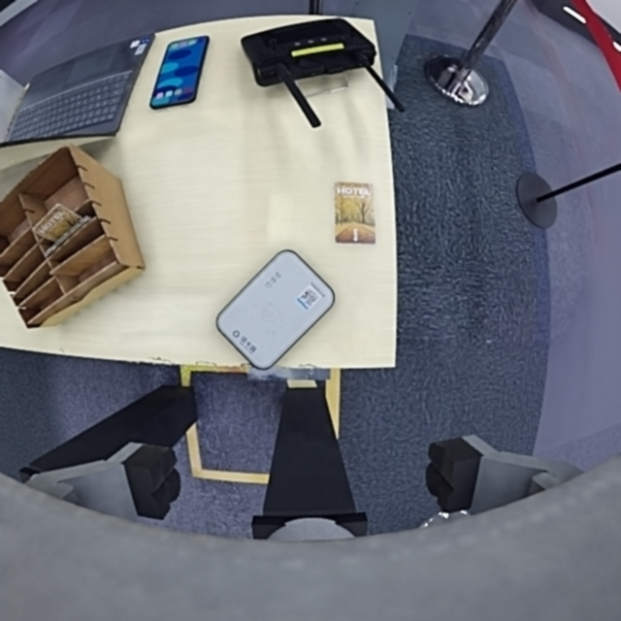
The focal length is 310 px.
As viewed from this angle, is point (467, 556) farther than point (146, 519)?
No

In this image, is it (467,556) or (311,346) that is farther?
(311,346)

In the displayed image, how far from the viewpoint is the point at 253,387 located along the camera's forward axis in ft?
3.648

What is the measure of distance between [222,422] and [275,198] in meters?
0.984

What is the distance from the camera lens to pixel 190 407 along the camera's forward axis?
3.433 ft

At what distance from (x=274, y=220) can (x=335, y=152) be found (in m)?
0.128

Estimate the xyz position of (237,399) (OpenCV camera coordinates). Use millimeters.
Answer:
(-279, 339, 1111)

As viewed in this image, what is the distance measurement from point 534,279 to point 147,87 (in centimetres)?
152.8

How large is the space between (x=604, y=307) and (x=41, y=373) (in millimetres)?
3021

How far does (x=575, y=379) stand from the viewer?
1.158m

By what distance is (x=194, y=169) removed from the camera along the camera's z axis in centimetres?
37.3

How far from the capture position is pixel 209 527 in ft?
3.667

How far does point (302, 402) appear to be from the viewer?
0.934 metres

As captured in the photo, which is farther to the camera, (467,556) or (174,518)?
(174,518)

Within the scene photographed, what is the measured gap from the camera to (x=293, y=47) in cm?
32.0

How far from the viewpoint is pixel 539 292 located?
44.88 inches

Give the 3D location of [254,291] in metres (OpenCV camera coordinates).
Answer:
(-0.066, -0.022, 0.357)
